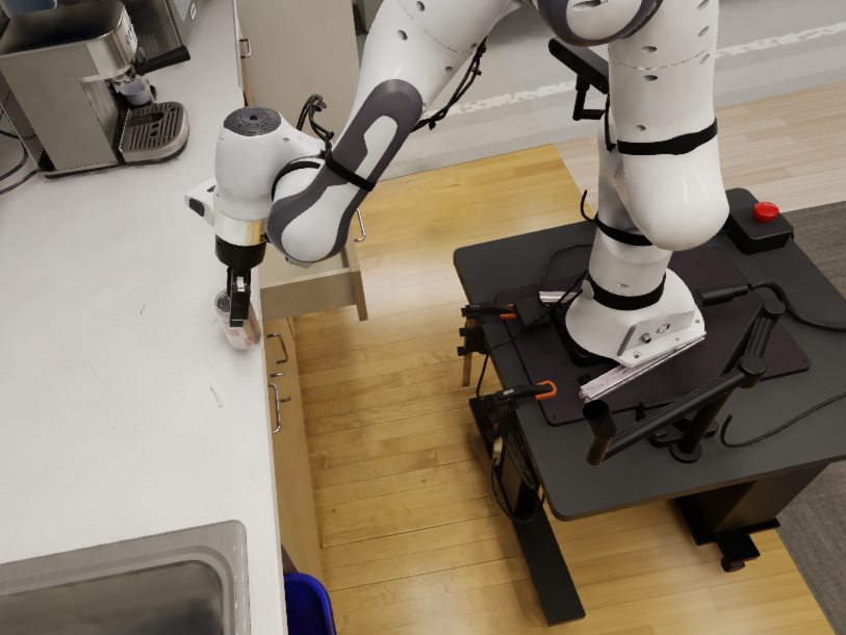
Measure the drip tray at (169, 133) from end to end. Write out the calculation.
Actual size ~ 15.6 cm
Opposite edges: (120, 139), (190, 128)
Size in pixels = sqrt((190 - 120)**2 + (139 - 128)**2) = 71 px
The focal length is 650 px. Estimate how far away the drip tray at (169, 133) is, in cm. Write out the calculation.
Distance = focal length * actual size / size in pixels = 650 * 15.6 / 71 = 142.8 cm
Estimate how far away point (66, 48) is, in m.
1.243
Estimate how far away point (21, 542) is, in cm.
94.2
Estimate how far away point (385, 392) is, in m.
2.033
